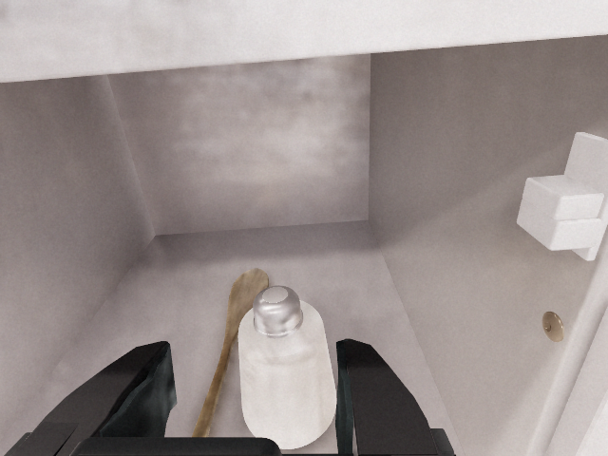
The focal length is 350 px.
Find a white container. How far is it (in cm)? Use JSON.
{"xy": [287, 342], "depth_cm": 15.1}
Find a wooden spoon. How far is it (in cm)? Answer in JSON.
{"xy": [258, 279], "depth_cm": 28.9}
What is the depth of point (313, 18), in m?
0.047
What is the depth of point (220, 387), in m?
0.201
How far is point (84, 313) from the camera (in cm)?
25.7
